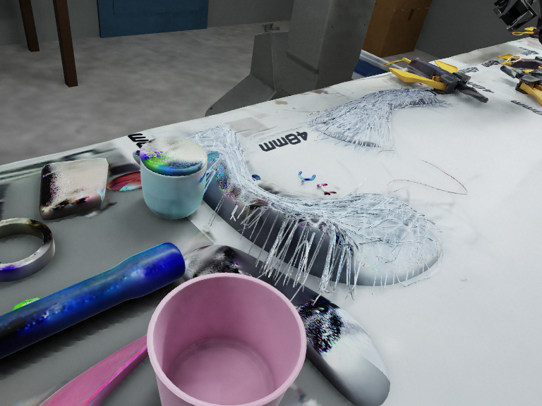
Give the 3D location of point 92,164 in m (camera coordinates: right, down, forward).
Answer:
(-0.218, -0.047, 0.513)

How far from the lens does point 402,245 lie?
0.487 meters

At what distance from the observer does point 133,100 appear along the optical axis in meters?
2.276

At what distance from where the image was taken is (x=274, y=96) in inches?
58.77

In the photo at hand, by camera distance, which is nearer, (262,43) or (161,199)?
(161,199)

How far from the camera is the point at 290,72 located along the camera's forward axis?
4.410 feet

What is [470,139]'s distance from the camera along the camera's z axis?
788 millimetres

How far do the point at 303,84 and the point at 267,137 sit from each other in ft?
2.293

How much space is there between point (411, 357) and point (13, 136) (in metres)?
1.969

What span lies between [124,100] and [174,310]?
2170 mm

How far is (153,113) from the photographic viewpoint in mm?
2200

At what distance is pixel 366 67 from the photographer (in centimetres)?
219.2

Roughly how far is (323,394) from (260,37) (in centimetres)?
135.0

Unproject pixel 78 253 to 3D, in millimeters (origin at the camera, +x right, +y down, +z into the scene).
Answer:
(-195, 51, 425)

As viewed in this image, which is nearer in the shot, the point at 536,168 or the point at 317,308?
the point at 317,308

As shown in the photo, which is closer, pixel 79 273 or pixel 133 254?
pixel 79 273

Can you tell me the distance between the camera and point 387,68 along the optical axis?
211.6 cm

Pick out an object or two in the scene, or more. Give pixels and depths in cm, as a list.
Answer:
- pink tub (212,335): 36.0 cm
